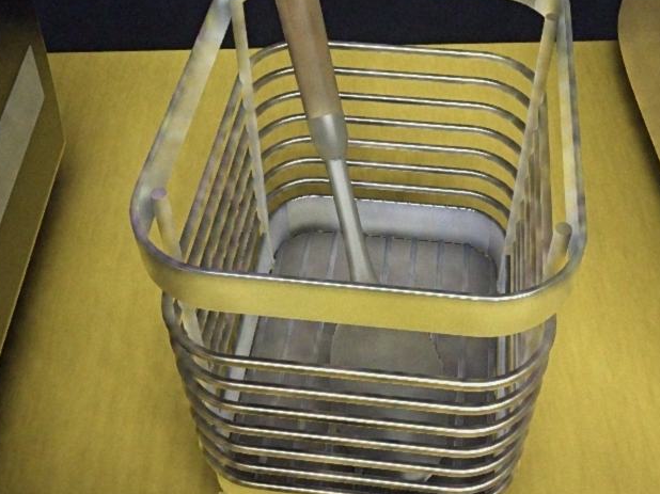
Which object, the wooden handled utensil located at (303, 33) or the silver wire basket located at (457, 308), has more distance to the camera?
the wooden handled utensil
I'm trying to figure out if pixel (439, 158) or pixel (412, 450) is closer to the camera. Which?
pixel (412, 450)
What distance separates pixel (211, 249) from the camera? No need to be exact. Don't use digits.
twenty centimetres
